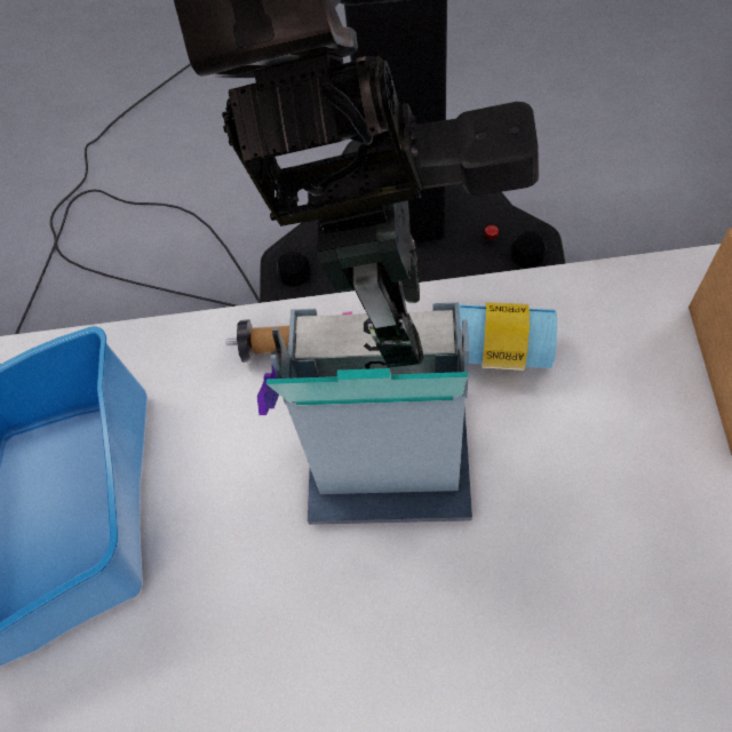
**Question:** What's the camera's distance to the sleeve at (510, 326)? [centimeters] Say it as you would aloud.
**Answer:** Eighty-seven centimetres.

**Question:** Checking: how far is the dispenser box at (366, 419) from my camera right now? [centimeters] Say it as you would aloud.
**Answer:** Sixty-nine centimetres.

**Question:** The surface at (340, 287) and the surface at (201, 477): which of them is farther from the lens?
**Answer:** The surface at (201, 477).

